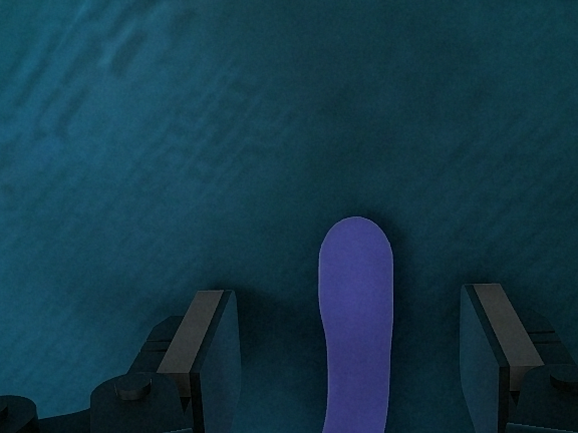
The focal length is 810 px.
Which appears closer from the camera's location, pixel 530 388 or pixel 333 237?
pixel 530 388

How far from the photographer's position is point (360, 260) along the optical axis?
0.449 feet

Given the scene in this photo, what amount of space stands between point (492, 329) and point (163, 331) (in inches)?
2.27

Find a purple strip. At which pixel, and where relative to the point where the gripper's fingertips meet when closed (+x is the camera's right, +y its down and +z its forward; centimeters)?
(363, 392), offset (0.3, 0.9, 0.0)

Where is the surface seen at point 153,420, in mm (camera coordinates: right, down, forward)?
(-18, 27, 107)

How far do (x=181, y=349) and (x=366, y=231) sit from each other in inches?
1.45

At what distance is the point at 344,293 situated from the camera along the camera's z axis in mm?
139

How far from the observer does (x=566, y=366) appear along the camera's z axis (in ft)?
0.366

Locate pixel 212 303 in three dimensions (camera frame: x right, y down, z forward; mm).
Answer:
(-14, 16, 147)

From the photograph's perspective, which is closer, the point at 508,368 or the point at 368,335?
the point at 508,368

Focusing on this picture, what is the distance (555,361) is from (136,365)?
6.7 cm

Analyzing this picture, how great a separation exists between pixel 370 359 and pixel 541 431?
61 mm

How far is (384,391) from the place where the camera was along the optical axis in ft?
0.513

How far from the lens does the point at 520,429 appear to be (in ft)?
0.297

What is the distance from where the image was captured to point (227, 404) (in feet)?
0.474

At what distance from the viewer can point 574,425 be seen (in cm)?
10.0

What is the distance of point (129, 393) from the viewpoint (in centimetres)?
11.2
